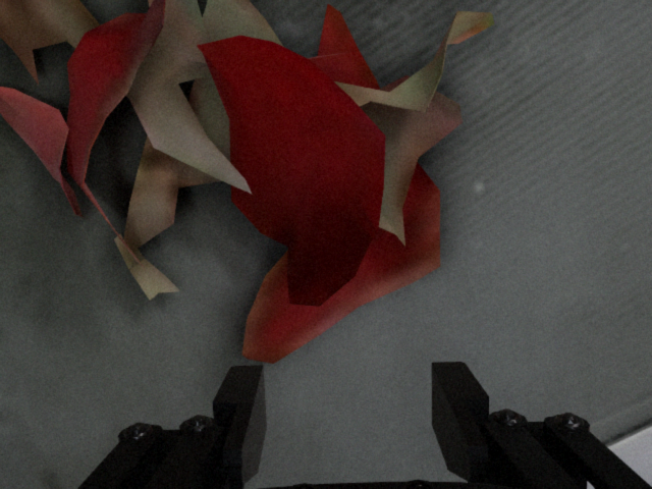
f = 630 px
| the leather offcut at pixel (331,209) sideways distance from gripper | left by 0.4 cm |
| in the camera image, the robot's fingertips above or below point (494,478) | above |
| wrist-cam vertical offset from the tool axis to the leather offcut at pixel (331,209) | up by 4.0 cm |
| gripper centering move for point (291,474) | left by 1.6 cm and down by 4.7 cm |
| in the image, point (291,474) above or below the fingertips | below |
